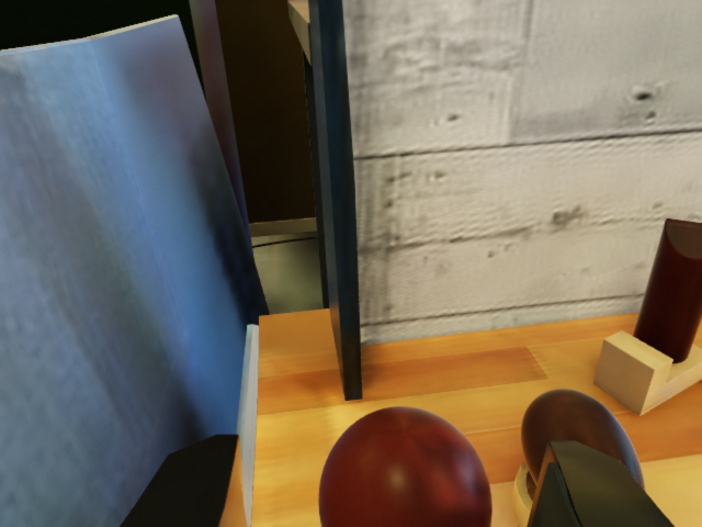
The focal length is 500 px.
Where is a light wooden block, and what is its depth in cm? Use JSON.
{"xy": [638, 370], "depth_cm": 24.8}
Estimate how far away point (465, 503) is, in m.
0.08
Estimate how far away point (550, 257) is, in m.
0.30
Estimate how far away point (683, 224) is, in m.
0.24
